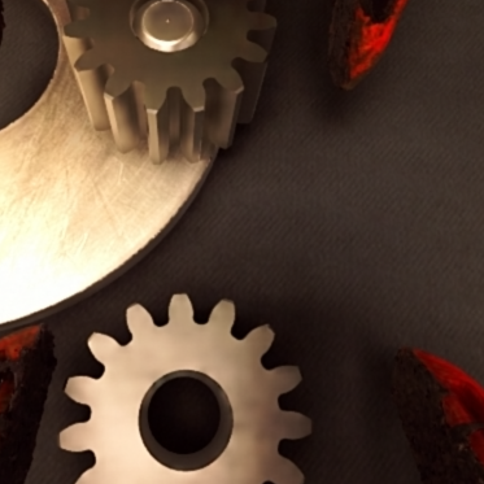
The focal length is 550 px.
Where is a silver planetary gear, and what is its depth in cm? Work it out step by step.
Position in the image: (152, 107)
Endpoints: (75, 78), (275, 17)
Span in pixels = √((275 - 75)² + (78 - 17)²) = 209 px
Physical span ≈ 4.1 cm
Distance from the camera = focal length × physical span / span in pixels = 550 × 4.1 / 209 = 10.8 cm
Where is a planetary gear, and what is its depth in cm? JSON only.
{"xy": [130, 447], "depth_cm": 9.0}
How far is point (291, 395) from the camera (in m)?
0.119
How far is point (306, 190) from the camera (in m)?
0.134
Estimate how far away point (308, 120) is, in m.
0.140
